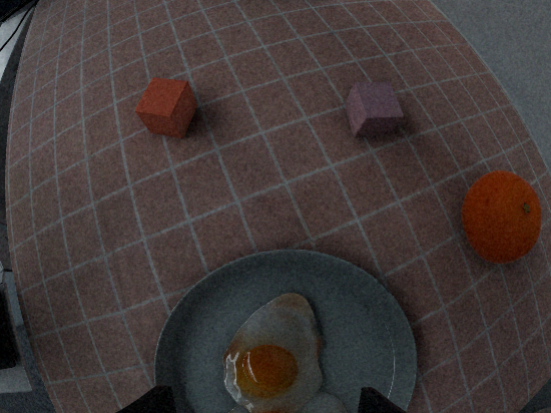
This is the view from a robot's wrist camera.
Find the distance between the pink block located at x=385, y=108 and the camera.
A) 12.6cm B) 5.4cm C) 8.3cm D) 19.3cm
D
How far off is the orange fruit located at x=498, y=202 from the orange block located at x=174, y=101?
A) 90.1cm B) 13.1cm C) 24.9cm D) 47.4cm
C
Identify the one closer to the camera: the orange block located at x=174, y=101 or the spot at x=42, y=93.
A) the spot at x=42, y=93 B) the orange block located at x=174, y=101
B
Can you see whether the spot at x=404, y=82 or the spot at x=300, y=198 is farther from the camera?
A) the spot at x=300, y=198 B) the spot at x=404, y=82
B
